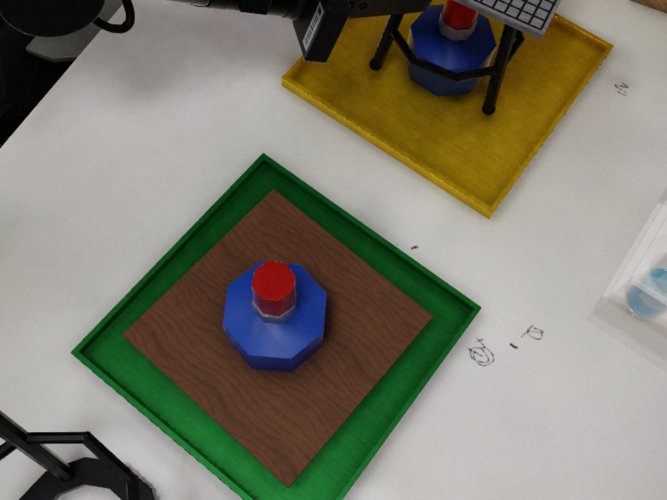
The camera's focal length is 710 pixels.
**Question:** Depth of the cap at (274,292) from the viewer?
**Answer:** 407 mm

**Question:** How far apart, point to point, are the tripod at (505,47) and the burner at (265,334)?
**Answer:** 263 mm

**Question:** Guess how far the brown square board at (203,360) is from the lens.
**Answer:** 474 mm

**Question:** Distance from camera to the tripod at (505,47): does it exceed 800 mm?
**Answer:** No

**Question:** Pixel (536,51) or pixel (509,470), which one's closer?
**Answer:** Pixel (509,470)

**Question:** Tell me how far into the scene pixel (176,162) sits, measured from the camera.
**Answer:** 544 mm

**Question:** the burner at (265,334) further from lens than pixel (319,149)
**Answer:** No

